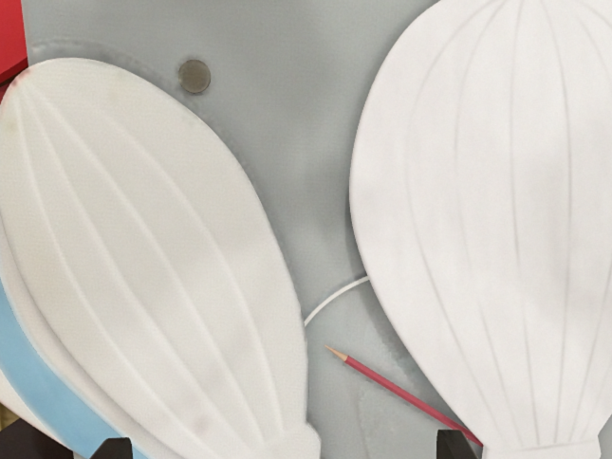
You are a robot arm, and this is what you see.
**Question:** Relative to the claw's center line in the wrist camera, how far up or down is the small round disc? Measure in meters.
**Answer:** up by 0.154 meters

**Question:** Relative to the claw's center line in the wrist camera, how far up or down is the white foam balloon seen at column 133, row 178? Measure in meters.
**Answer:** up by 0.082 meters

**Question:** I need the distance between the fingertips and the red pencil. Measure in meters.
**Answer:** approx. 0.219 meters

**Question:** Is the small round disc on the gripper's right or left side?
**Answer:** left

**Question:** Looking down the gripper's axis, how far ahead of the tips is the white foam balloon seen at column 133, row 178? Measure in meters.
**Answer:** approx. 0.203 meters

**Question:** How far is the small round disc from where the picture was taken? Measure in meters.
**Answer:** approx. 0.356 meters

**Question:** would 0.09 meters of forward travel leave the gripper short of the spot at pixel column 571, row 304
True or false?
**Answer:** true

